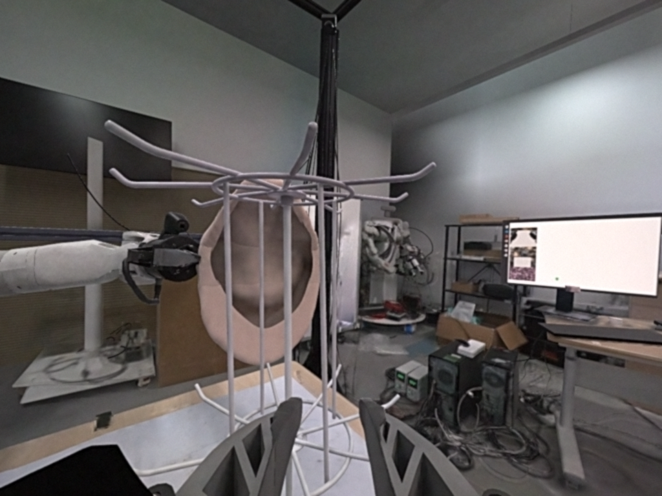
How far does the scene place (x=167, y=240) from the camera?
42.7cm

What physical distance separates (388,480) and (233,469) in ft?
0.155

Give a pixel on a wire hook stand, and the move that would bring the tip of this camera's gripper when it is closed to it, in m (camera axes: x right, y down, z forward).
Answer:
(285, 194), offset (-0.031, -0.117, 0.072)

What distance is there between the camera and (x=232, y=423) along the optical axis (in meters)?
0.172

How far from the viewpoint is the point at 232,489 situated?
80 millimetres

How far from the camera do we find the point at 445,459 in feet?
0.244

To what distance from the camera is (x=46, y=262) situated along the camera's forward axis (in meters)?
0.446

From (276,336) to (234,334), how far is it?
0.060 metres

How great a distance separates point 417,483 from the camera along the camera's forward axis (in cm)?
7.2

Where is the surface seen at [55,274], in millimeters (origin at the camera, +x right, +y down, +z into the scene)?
(-474, 45, 448)

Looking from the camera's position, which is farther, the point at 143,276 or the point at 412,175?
the point at 143,276

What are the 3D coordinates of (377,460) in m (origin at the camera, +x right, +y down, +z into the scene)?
(0.015, 0.069, 0.084)

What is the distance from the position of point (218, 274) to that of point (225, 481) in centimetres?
36.0

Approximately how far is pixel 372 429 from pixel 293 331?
0.323 m

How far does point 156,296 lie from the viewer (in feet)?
1.565

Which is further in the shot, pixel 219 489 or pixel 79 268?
pixel 79 268

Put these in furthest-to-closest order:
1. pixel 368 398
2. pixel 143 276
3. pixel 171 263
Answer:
pixel 143 276
pixel 171 263
pixel 368 398

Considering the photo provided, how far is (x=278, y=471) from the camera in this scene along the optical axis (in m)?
0.086
